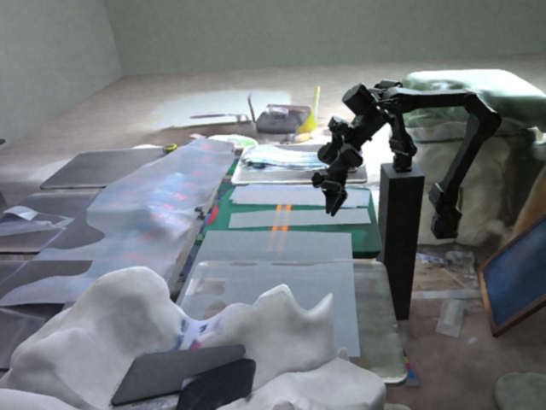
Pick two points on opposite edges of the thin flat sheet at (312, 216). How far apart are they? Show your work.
Physical size ≈ 47.9 cm
Edges: (230, 219), (368, 215)
Size in the image = √((368 − 230)² + (219 − 215)²) = 138 px
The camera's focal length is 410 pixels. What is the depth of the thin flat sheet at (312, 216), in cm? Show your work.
Depth = focal length × physical size ÷ size in the image = 410 × 47.9 ÷ 138 = 142.3 cm
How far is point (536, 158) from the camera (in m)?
2.01
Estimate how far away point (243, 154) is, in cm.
196.0
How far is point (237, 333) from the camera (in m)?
0.76
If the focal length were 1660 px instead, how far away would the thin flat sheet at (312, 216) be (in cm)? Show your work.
Depth = focal length × physical size ÷ size in the image = 1660 × 47.9 ÷ 138 = 576.2 cm
